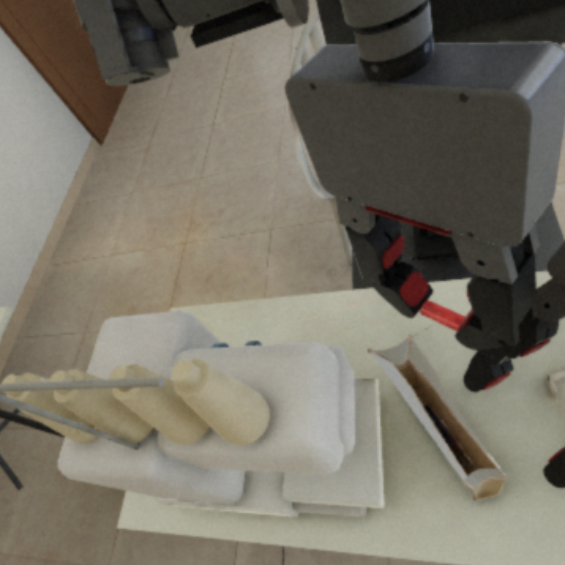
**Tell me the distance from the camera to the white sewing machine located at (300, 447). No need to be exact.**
14in

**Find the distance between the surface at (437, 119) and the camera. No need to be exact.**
10in

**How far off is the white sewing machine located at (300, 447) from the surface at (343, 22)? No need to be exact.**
16in

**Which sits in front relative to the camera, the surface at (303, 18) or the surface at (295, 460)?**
the surface at (295, 460)

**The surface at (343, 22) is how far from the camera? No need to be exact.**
17in

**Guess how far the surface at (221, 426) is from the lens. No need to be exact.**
13in

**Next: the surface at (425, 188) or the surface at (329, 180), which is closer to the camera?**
the surface at (425, 188)

